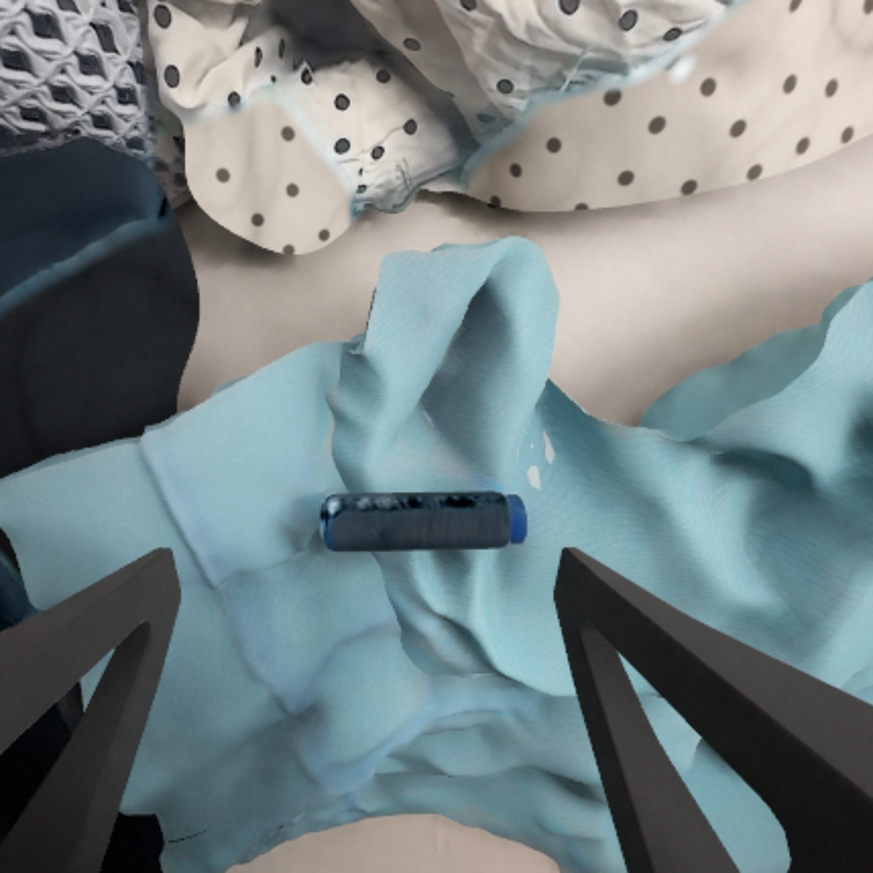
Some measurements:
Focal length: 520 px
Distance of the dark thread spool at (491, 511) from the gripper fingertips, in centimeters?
That's about 5.4cm.
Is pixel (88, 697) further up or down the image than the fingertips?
Pixel (88, 697) is further down in the image.
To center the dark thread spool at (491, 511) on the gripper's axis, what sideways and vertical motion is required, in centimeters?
Shift 3.5cm to the right and 1.3cm down.
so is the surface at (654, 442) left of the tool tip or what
No
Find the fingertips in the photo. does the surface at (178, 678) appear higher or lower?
In the photo, the surface at (178, 678) appears lower than the fingertips.
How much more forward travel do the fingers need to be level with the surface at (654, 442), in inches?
That'd be 1.9in.
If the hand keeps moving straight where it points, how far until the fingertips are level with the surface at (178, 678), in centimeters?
Something like 2.4cm.
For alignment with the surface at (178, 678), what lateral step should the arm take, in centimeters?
Looks like 6.0cm to the left.
